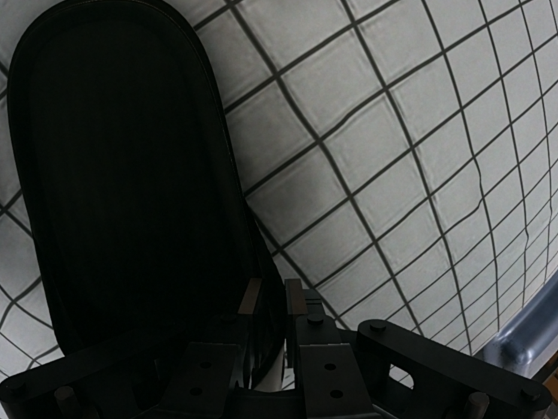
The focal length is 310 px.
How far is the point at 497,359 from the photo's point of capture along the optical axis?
1.582 feet

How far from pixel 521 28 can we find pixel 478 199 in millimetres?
133

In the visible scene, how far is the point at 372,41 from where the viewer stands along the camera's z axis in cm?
13.4

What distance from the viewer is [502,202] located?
0.209 meters

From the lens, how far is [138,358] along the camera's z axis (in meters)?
0.070

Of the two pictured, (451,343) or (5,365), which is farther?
(451,343)

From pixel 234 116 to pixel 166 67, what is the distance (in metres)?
0.040

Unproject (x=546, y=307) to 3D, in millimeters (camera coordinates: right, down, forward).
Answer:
(491, 177, 409)

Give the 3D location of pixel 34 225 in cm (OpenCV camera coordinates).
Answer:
(-9.6, 0.6, 9.8)

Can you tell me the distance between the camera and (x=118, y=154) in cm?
10.9

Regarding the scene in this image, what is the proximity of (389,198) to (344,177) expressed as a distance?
35mm

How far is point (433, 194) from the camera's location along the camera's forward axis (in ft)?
0.603

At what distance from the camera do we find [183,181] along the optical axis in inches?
4.84

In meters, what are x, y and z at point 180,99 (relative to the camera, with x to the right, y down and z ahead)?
(-0.037, -0.041, 0.109)

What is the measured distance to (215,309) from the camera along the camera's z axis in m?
0.156

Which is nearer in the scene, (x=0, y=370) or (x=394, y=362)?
(x=394, y=362)

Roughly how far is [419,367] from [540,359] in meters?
0.643

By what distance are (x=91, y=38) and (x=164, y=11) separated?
2.8 cm

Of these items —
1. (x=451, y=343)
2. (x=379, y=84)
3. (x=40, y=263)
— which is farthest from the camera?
(x=451, y=343)

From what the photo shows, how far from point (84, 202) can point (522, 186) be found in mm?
299

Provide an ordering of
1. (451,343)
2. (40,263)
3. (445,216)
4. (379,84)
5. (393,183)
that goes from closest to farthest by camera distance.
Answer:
(40,263)
(379,84)
(393,183)
(445,216)
(451,343)

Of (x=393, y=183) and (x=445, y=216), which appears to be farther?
(x=445, y=216)

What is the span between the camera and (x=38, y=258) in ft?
0.325
